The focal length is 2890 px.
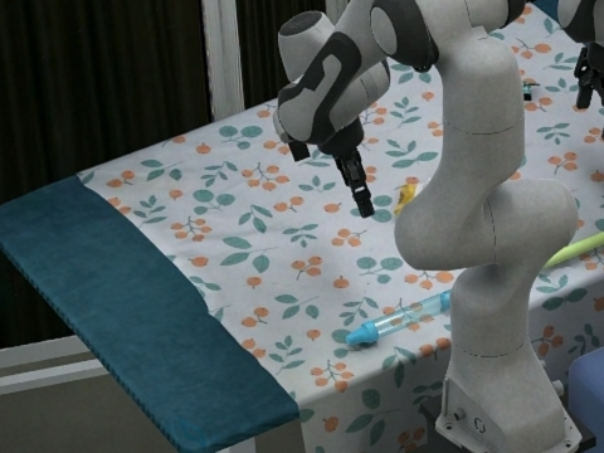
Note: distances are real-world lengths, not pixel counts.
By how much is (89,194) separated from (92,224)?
0.273 feet

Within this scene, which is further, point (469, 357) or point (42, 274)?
point (42, 274)

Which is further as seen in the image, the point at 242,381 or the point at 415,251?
the point at 242,381

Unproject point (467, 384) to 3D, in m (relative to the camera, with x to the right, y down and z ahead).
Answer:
(0.235, 0.225, 4.117)

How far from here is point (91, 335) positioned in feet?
14.50

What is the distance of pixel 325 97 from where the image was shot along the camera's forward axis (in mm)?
4110

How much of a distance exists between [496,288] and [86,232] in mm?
863

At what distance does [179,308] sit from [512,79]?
84.8 cm

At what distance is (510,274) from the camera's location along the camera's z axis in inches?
157.95

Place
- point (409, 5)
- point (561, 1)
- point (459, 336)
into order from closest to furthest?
point (409, 5)
point (459, 336)
point (561, 1)

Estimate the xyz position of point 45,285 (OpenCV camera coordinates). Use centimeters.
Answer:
(-40.1, 9.2, 452.8)

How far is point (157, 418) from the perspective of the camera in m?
4.26

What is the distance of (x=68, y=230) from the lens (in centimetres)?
463.7

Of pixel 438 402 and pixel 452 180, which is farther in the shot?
pixel 438 402

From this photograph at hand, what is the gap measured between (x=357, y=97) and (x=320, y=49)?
9.8cm

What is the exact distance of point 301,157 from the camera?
170.73 inches

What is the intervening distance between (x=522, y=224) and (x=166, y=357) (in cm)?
67.7

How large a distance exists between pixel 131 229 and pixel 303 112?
57.4 cm

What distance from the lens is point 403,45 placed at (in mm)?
3816

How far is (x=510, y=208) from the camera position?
3.96 metres

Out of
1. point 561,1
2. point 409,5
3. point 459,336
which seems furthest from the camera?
point 561,1

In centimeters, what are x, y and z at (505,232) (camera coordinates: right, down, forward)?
(27.8, 0.8, 396.2)

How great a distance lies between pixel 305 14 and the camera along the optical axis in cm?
427.5
